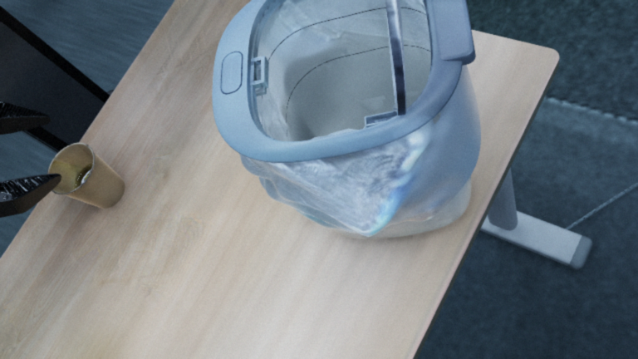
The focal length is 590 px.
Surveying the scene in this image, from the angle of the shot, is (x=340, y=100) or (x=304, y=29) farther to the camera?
(x=340, y=100)

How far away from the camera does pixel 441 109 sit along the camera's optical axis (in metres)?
0.441

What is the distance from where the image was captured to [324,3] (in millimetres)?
564

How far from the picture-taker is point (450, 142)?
1.597ft

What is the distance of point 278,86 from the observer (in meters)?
0.613

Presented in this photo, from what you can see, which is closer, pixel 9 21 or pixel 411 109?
pixel 411 109

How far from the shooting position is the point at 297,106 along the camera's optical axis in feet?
2.138

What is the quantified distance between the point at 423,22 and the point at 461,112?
0.395 feet

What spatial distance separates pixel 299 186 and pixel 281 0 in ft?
0.582

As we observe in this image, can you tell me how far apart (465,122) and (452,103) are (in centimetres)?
4.5

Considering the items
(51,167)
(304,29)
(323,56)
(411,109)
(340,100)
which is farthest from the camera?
(51,167)

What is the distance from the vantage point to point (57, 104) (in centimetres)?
106.9

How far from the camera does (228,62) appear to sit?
0.523m

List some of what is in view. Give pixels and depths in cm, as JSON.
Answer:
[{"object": "whitish container", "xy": [444, 152], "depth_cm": 48.9}, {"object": "brown paper cup", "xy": [102, 193], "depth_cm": 79.6}]

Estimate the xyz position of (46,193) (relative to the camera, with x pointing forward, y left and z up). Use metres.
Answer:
(0.636, 0.292, -0.015)

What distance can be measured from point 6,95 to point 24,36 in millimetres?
101

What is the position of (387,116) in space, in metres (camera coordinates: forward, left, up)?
(0.457, -0.053, 0.048)

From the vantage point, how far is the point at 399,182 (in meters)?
0.468
